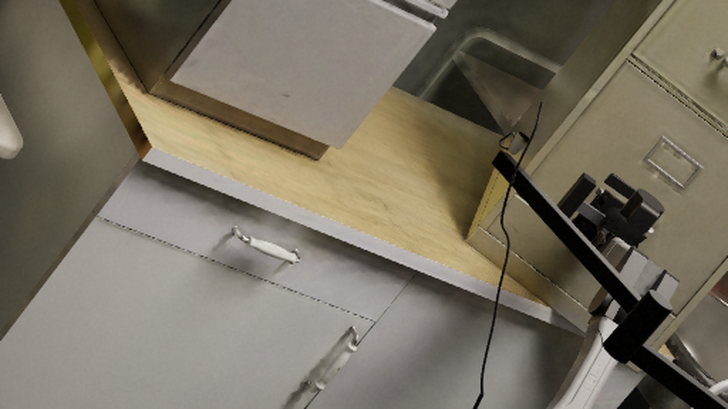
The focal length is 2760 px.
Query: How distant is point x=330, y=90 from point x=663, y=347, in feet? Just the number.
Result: 2.9
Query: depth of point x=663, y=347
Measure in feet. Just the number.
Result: 16.4
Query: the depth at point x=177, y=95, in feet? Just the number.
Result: 14.5
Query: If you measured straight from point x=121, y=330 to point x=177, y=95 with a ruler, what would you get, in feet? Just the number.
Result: 1.3
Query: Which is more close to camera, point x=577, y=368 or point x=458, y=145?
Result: point x=577, y=368
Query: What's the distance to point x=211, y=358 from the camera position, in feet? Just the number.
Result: 15.0
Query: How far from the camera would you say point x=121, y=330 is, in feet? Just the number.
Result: 14.7
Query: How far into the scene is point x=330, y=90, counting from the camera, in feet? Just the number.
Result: 14.8
